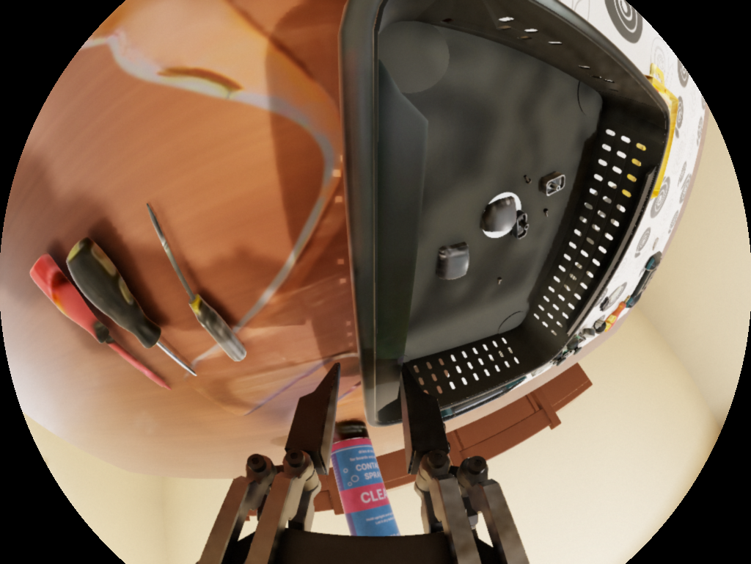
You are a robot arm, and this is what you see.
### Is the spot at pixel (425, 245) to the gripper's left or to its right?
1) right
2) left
1

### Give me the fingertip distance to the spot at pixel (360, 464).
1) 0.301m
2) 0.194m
2

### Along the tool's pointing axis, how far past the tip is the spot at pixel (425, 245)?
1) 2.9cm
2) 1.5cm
1

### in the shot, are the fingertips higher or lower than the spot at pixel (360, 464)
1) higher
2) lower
1

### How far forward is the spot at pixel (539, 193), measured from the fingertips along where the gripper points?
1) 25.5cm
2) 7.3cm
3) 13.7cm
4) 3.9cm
4

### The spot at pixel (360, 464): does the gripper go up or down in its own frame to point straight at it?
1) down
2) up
1

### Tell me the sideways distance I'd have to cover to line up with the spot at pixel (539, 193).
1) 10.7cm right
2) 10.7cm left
1

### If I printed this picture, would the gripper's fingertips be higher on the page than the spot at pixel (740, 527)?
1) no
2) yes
2

